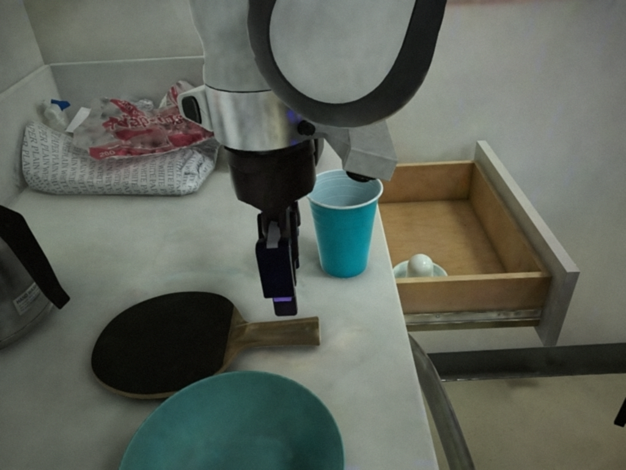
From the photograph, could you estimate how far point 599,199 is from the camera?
3.964 ft

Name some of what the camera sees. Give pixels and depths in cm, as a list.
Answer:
- small white bottle [53, 114]: 94.5 cm
- black paddle [148, 333]: 56.6 cm

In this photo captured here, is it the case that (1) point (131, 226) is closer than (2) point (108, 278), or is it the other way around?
(2) point (108, 278)

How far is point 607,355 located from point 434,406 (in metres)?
1.211

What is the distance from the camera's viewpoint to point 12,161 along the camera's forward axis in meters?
0.865

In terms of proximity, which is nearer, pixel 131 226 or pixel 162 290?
pixel 162 290

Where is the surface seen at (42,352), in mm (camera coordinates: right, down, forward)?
(-306, 133, 567)

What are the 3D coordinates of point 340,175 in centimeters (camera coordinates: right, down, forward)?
(3.6, -7.6, 64.7)

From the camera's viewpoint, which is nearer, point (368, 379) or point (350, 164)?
point (350, 164)

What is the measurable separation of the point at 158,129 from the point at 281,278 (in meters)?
0.498

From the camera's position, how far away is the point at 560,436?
139.2 cm

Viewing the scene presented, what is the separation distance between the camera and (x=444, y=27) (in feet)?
3.216

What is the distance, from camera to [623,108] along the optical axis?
1.078 meters

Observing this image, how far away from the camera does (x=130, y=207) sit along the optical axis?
0.826 m

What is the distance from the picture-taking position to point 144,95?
1.040m

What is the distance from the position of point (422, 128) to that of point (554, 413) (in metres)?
0.950

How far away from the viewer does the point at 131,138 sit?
2.750 ft

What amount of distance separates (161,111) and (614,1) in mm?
879
